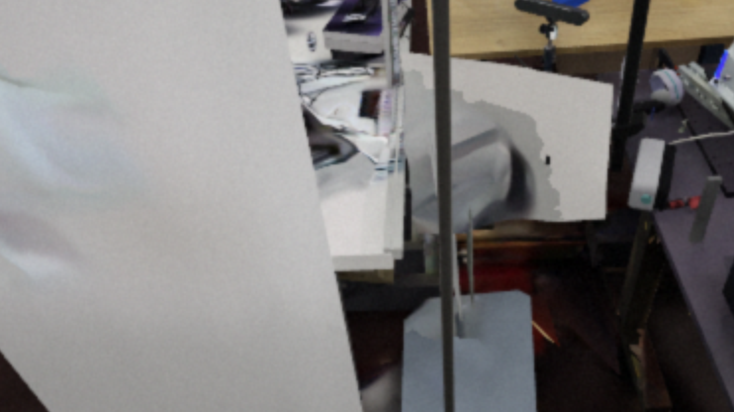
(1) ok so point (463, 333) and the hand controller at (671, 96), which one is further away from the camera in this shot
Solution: Point (463, 333) is deeper.
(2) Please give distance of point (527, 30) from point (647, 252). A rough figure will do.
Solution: They're about 2 ft apart.
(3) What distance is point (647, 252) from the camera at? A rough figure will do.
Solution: It's about 6 ft away.
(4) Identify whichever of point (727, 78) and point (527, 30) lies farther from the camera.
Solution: My answer is point (527, 30).
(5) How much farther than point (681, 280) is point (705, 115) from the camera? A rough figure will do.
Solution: Roughly 1 ft farther from the camera.
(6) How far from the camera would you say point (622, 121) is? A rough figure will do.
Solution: Approximately 5 ft.
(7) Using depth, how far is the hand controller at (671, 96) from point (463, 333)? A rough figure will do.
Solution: I get 3 ft.
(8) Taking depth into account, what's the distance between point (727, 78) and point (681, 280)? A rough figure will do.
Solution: 2 ft
